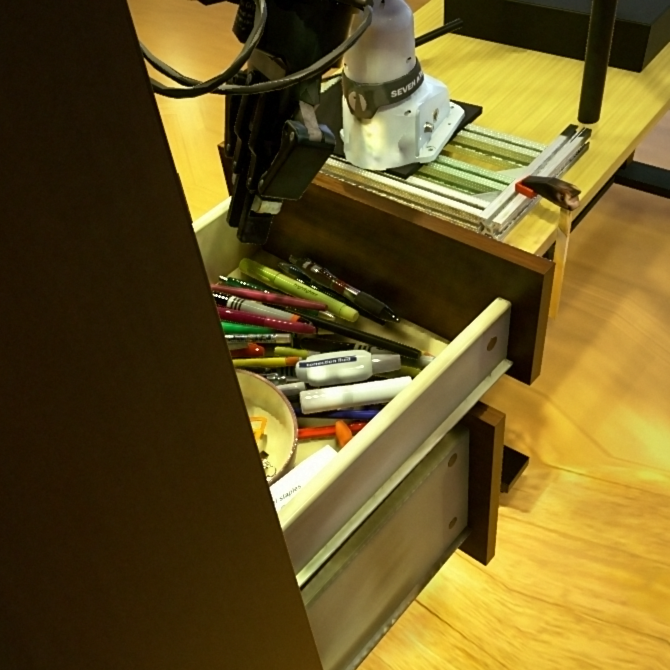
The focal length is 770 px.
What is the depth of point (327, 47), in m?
0.460
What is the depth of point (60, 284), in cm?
24.0
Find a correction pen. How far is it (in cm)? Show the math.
Position in the image: (351, 364)
Edge pixels: (296, 373), (371, 363)
Apparent size = sqrt((371 - 296)^2 + (373 - 363)^2) = 76 px
Physical size: about 6.3 cm
Distance = focal length * physical size / apparent size = 770 * 6.3 / 76 = 63.8 cm
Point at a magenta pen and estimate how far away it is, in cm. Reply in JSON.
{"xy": [242, 315], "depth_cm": 69.6}
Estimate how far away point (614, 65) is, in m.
1.438
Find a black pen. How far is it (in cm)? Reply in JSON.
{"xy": [401, 350], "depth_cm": 64.8}
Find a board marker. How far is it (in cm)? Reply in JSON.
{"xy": [360, 398], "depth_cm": 61.0}
